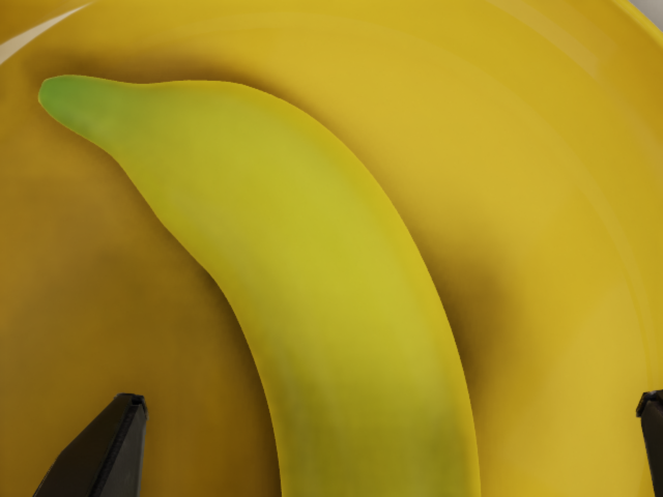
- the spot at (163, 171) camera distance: 5 in.
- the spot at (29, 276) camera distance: 6 in.
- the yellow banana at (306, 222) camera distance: 5 in.
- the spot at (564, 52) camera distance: 6 in.
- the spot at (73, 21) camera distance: 6 in.
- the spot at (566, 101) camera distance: 6 in.
